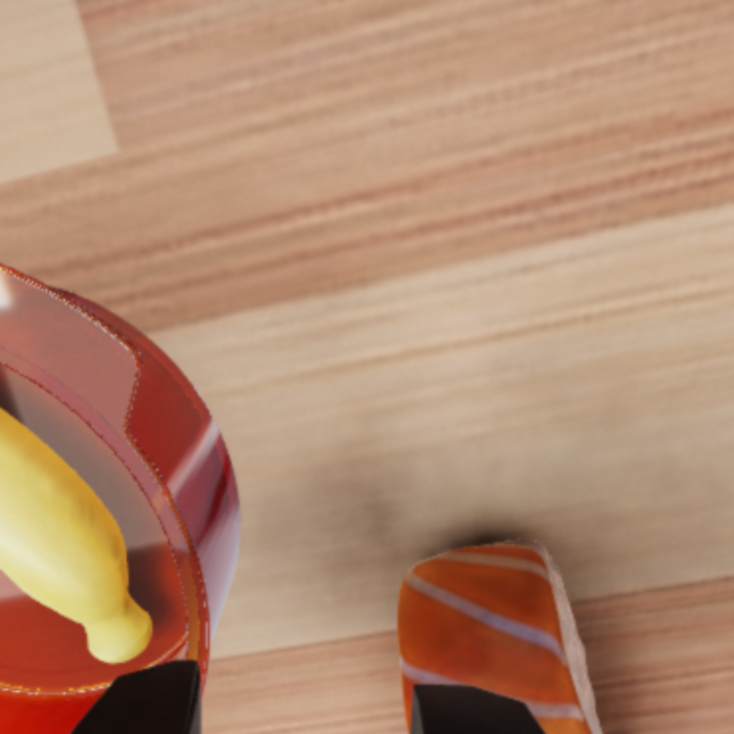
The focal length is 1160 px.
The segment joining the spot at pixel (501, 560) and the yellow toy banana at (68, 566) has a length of 6.7 cm.
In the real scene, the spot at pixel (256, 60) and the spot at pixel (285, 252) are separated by 2.8 cm, point to point.
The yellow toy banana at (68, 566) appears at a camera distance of 17.6 cm.
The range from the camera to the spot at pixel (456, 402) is 18.4 cm.
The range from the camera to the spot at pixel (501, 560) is 17.7 cm.
